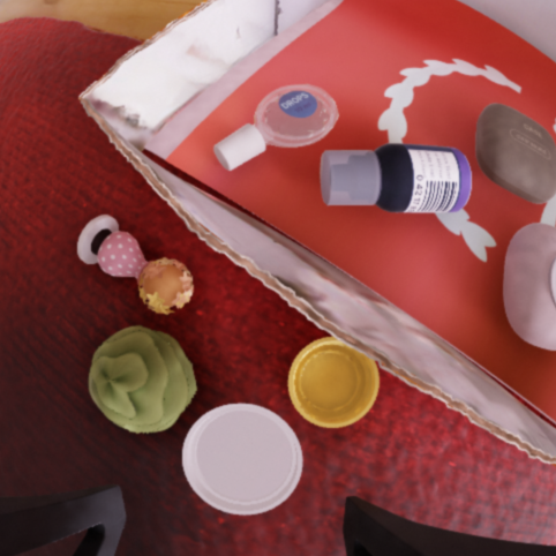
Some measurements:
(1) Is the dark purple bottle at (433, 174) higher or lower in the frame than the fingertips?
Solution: higher
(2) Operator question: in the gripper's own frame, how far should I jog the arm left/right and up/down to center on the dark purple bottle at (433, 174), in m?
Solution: right 0.07, up 0.11
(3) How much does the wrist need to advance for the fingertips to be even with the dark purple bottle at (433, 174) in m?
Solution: 0.02
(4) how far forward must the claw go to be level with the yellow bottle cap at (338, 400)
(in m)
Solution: 0.03
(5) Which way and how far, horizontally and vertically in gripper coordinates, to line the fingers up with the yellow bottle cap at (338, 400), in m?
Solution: right 0.04, up 0.03
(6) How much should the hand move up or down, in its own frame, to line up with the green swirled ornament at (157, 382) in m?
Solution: up 0.04
